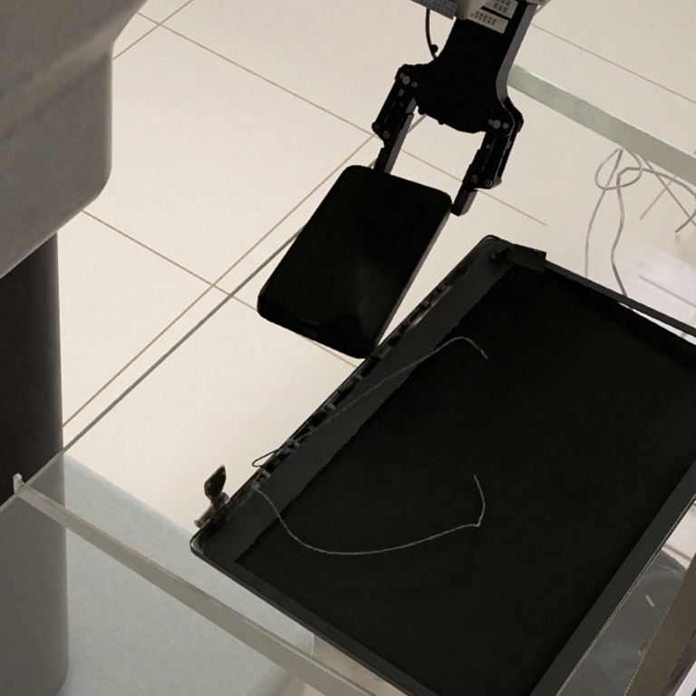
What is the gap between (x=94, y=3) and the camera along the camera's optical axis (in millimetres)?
977

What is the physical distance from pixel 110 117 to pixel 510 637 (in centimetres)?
43.6

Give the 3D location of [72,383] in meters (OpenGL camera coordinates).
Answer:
(-0.354, -0.046, -2.154)

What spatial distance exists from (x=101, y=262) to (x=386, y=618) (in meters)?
1.448

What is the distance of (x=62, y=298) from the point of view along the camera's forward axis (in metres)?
2.250

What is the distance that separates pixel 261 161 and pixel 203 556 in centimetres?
158.5

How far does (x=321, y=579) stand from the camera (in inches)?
36.97

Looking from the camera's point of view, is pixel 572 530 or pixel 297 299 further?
pixel 297 299

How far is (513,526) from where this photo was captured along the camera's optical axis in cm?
97.9

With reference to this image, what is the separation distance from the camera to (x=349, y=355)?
1.055 m

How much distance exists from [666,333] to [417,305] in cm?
16.5

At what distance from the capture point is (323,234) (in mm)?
1108

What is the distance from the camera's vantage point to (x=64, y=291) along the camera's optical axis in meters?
2.260

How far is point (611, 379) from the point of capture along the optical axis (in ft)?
3.492

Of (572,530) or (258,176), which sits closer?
(572,530)

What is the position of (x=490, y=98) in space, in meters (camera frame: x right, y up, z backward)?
(0.095, 0.167, -1.117)

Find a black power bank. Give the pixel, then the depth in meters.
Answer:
(315, 290), 1.073 meters
